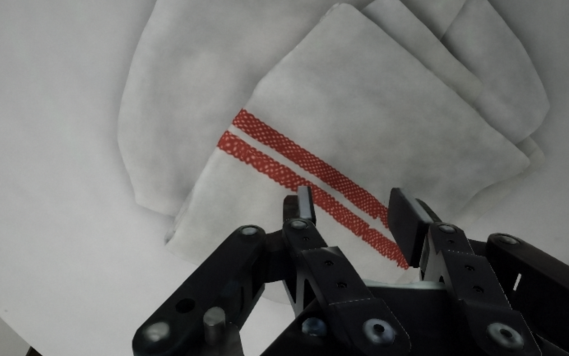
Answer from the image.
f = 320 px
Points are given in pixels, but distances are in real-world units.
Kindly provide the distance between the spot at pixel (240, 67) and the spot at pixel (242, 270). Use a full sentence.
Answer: The Euclidean distance from the spot at pixel (240, 67) to the spot at pixel (242, 270) measures 11 centimeters.
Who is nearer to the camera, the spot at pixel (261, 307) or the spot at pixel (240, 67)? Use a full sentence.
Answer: In the comparison between the spot at pixel (261, 307) and the spot at pixel (240, 67), the closer to the camera is the spot at pixel (240, 67).
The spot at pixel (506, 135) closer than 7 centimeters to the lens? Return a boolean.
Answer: false
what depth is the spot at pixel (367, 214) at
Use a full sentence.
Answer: From the lens, the spot at pixel (367, 214) is about 19 centimeters away.
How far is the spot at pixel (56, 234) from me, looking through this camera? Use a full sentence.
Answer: The spot at pixel (56, 234) sits 24 centimeters from the camera.
